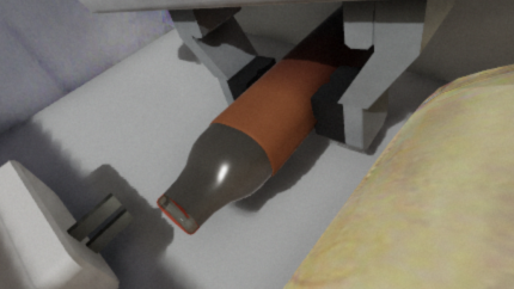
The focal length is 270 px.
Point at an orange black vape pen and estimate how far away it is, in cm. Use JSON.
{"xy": [222, 168], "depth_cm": 6.8}
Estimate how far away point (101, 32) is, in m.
0.180
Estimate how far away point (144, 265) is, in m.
0.092
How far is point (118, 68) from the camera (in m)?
0.190
